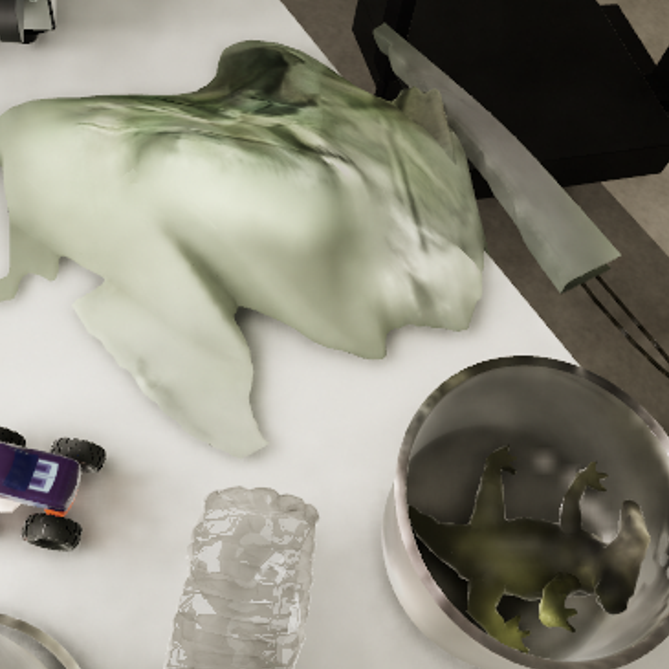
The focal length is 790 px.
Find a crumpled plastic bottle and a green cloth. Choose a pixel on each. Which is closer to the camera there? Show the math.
Crumpled plastic bottle: pixel (242, 578), depth ≈ 37.7 cm
Green cloth: pixel (339, 239), depth ≈ 48.1 cm
Depths: 37.7 < 48.1
Closer to the camera: crumpled plastic bottle
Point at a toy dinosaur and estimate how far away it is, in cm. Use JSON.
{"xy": [548, 569], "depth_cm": 39.7}
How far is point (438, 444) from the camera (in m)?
0.46
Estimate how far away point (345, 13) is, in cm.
176.0
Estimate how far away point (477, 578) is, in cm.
40.4
